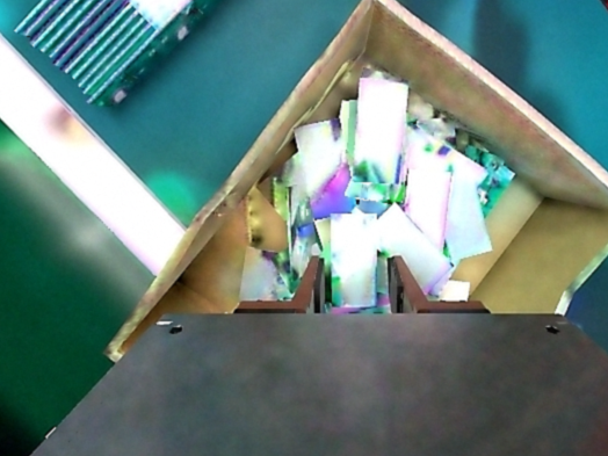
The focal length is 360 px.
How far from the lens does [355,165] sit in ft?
0.649

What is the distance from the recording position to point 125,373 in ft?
0.362

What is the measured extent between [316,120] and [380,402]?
184 mm

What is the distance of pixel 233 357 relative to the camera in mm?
113

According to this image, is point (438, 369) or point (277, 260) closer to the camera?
point (438, 369)

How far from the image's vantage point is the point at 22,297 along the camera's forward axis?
29.7 centimetres

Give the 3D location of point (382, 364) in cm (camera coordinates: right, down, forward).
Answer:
(2.3, 3.8, 10.5)

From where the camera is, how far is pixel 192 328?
12.9cm

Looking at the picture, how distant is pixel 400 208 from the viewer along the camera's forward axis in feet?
0.699

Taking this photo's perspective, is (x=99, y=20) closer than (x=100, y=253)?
Yes

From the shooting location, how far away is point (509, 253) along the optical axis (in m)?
0.233

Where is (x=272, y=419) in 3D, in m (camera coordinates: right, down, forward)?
(-0.006, 0.044, 0.091)

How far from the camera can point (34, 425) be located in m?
0.321

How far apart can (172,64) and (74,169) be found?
0.099 metres

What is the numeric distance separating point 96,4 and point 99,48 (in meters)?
0.025

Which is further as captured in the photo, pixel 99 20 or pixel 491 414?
pixel 99 20

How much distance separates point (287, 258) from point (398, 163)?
9.6cm
